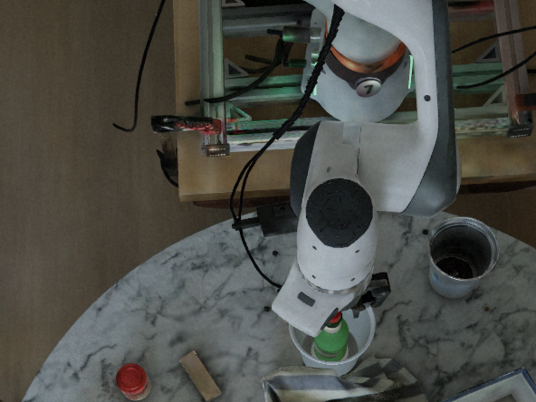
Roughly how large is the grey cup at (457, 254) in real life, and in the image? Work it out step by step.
Real size: about 9.6 cm
Endpoints: (432, 230), (481, 277)
Apparent size = sqrt((481 - 432)^2 + (277 - 230)^2) = 68 px
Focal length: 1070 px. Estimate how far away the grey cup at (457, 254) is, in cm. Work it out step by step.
Depth = focal length * real size / apparent size = 1070 * 9.6 / 68 = 151.1 cm
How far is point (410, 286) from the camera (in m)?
1.60
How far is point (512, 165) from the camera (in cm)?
168.3
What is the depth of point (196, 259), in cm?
164.1
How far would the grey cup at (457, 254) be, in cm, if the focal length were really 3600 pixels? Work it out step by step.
Depth = focal length * real size / apparent size = 3600 * 9.6 / 68 = 508.2 cm
